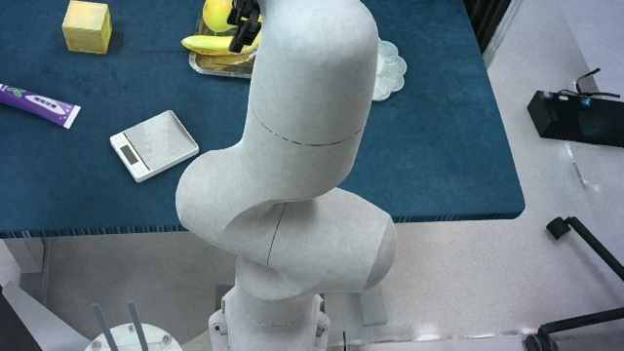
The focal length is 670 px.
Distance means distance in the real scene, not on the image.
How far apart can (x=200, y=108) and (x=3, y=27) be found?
17.06 inches

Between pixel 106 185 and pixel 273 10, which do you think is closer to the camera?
pixel 273 10

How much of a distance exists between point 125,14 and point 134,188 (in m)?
0.42

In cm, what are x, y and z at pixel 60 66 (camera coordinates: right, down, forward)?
(-48.1, -20.8, 129.0)

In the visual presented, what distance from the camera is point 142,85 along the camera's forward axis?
1.29 m

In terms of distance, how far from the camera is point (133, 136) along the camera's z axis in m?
1.20

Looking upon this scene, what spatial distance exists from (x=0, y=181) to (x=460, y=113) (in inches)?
33.74

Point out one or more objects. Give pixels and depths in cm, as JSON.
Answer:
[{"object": "black rectangular box", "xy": [555, 114], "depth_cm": 220.8}, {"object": "white kitchen scale", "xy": [167, 134], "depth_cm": 121.1}, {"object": "yellow block", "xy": [79, 28], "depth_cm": 126.1}, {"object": "yellow banana", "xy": [218, 46], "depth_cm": 131.7}, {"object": "black bar", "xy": [544, 330], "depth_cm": 181.0}]

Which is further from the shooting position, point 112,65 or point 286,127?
point 112,65

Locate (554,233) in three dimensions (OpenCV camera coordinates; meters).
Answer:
(0.733, 0.175, 2.035)

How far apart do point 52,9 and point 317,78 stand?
1.03m

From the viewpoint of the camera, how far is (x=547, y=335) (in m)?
1.83

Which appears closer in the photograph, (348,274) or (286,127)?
(286,127)

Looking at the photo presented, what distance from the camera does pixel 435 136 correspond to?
1298 mm

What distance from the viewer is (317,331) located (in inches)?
39.48

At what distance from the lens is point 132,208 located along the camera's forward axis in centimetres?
114.4

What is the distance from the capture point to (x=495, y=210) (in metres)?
1.22

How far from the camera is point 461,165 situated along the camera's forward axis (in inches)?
49.93
